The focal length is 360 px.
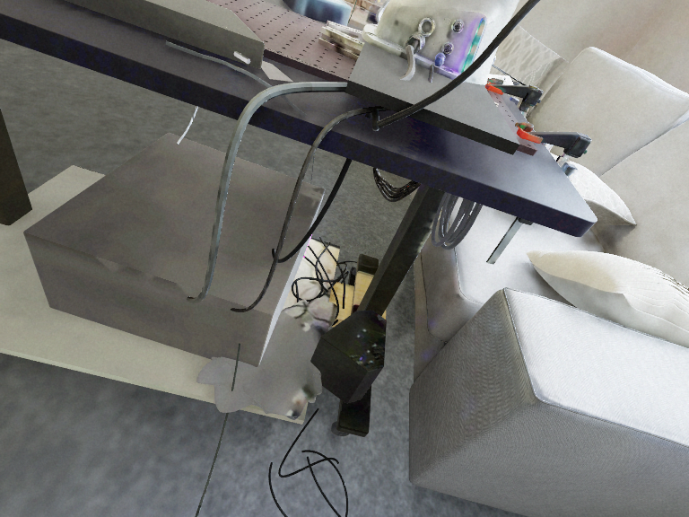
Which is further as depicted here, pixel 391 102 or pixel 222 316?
pixel 222 316

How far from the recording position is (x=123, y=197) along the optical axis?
793 millimetres

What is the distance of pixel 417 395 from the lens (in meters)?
0.935

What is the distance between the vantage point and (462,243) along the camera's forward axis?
3.088 feet

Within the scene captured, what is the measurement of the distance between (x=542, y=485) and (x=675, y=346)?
0.392 metres

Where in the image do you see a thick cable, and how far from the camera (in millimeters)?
(228,168), 382 millimeters

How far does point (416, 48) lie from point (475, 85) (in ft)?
0.394

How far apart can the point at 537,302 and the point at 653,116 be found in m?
1.228

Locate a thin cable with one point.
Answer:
(328,127)

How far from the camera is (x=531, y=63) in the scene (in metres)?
1.911

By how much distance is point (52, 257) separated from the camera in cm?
68.5

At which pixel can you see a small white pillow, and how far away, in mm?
(657, 302), 701 mm

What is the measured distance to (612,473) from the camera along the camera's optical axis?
2.138ft

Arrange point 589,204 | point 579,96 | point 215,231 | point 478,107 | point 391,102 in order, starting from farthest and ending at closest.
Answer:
point 579,96 > point 589,204 > point 478,107 > point 215,231 > point 391,102

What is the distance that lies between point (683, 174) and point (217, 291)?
4.640 ft

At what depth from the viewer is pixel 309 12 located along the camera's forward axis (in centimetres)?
73.7

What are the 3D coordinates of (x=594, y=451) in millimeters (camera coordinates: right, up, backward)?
(418, -322, -610)

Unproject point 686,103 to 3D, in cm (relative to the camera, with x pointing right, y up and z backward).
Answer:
(124.4, 56.2, -132.5)

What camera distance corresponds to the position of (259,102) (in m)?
0.369

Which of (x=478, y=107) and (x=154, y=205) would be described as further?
(x=154, y=205)
